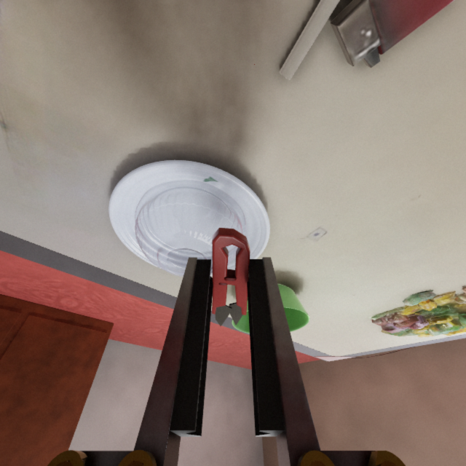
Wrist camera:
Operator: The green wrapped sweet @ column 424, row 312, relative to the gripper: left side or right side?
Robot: Going by the photo, right.
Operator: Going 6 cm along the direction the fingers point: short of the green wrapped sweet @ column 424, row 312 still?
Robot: Yes.
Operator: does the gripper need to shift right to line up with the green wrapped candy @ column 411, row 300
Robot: Yes.
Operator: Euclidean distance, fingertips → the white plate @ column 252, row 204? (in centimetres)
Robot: approx 6 cm
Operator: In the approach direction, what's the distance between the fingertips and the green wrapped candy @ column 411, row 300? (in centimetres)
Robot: About 8 cm along the axis.
